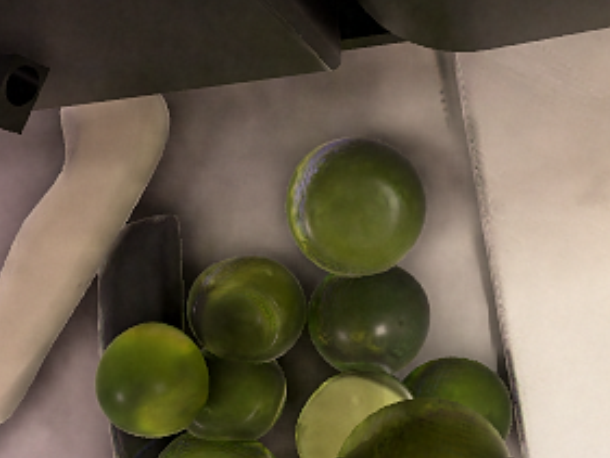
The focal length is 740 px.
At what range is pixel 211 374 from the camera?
26.5 centimetres

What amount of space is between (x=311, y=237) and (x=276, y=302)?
2.7 cm

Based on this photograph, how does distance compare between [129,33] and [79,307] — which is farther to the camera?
[79,307]

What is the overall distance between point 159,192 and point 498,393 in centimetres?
14.3

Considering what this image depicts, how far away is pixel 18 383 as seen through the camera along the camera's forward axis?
0.280 metres

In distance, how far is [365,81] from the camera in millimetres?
254

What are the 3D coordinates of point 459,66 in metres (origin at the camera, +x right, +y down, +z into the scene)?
(0.051, -0.053, 0.240)

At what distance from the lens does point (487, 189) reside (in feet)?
0.810

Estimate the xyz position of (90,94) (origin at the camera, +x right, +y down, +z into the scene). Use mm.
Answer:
(-45, -28, 163)

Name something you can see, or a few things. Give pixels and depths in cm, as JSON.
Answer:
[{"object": "green lime", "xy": [172, 380], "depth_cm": 24.9}]

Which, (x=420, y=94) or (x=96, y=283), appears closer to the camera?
(x=420, y=94)

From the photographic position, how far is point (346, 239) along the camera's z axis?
0.248 metres

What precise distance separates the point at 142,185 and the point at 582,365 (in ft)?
0.550

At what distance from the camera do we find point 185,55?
0.462 ft

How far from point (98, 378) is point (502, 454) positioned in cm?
14.6

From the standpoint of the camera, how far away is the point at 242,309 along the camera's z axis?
0.266 m

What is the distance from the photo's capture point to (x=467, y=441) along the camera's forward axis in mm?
162
